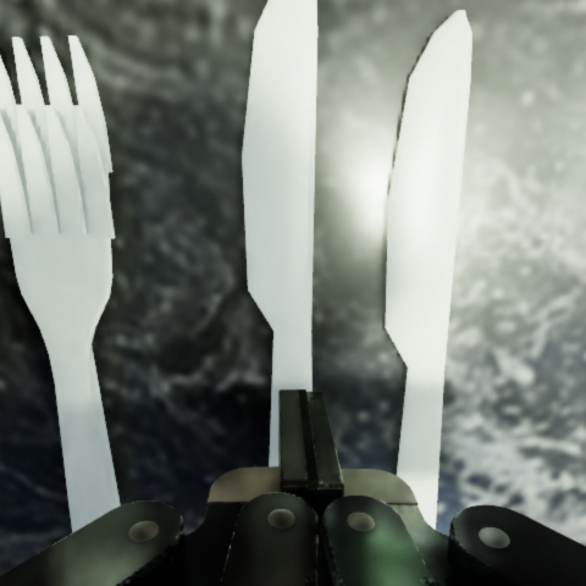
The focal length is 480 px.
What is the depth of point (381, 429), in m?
0.121
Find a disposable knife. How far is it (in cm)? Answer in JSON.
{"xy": [282, 97], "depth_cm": 10.0}
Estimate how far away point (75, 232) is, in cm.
10.2
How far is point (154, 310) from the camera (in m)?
0.113
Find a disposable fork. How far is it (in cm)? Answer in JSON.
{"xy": [64, 319], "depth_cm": 10.4}
